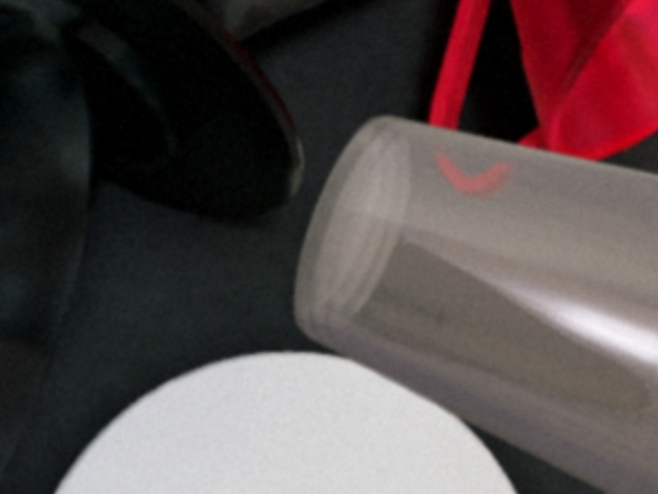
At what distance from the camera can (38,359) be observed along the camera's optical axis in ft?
0.70

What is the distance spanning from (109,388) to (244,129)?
2.38 inches

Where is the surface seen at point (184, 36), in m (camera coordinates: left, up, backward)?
(0.021, 0.030, -0.166)

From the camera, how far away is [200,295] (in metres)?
0.22

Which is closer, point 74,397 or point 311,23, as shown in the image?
point 74,397

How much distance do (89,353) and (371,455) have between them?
0.187ft

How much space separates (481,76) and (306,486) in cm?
10.0

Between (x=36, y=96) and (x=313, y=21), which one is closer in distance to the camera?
(x=36, y=96)

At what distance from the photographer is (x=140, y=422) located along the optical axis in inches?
7.76

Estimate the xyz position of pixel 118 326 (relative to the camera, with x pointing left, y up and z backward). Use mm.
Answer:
(39, -15, -218)

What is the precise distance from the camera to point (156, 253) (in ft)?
0.74

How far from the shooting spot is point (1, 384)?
0.21 meters

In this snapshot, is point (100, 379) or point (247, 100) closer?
point (247, 100)

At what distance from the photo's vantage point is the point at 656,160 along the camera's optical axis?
241mm

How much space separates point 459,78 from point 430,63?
0.03 m

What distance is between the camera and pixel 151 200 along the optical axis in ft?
0.75

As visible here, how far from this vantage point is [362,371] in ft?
0.67
